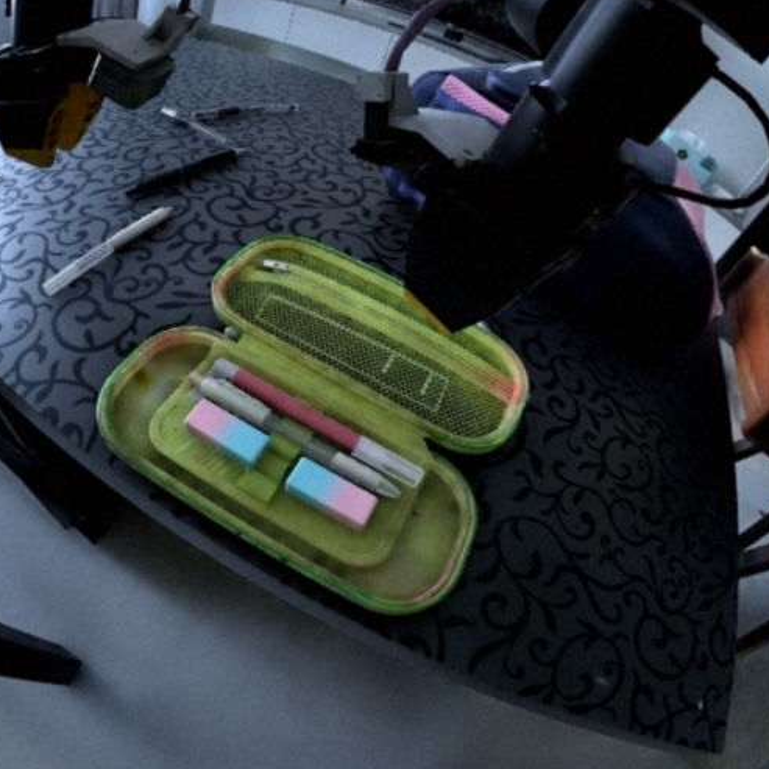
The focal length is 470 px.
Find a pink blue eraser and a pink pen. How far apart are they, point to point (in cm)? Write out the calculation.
Pink blue eraser: at (347, 498), depth ≈ 24.4 cm
Pink pen: at (370, 454), depth ≈ 26.2 cm
Difference across the image ≈ 2.5 cm
Depth difference = 26.2 - 24.4 = 1.8 cm
Straight-line distance = √(difference across the image² + depth difference²) = √(2.5² + 1.8²) = 3.1 cm
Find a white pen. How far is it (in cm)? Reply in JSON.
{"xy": [244, 401], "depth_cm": 25.1}
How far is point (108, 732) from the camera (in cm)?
42.3
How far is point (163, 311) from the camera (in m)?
0.29
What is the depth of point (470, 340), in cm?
33.8
